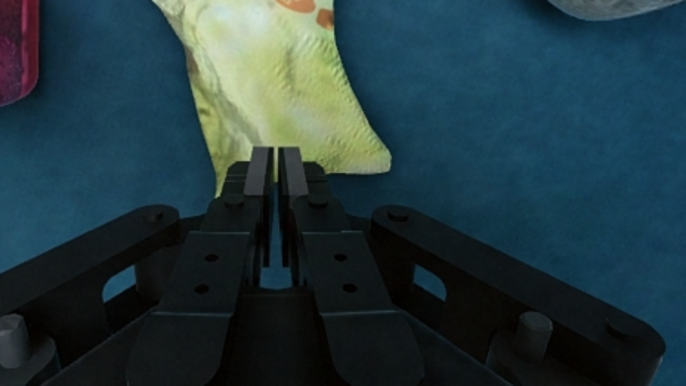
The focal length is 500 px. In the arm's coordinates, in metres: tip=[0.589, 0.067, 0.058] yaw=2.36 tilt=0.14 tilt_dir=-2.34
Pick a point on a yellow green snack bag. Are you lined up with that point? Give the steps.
Yellow green snack bag: at (263, 67)
Going straight down, the gripper lands at: (276, 137)
Error right in the image ≈ -0.006 m
Error up in the image ≈ 0.031 m
Image right, in the arm's axes = (cos(yaw), sin(yaw)) = (cos(2.36), sin(2.36)) = (-0.710, 0.704)
Image up, in the arm's axes = (-sin(yaw), cos(yaw)) = (-0.704, -0.710)
Move = error right × image right + error up × image up = -0.006 × (-0.710, 0.704) + 0.031 × (-0.704, -0.710) = (-0.018, -0.026) m
Goal = tip + move = (0.589, 0.067) + (-0.018, -0.026) = (0.571, 0.041) m
Distance to move = √((-0.018)² + (-0.026)²) = 0.032 m
Lined up (within 0.02 m)? 0.032 ≥ 0.02, so no
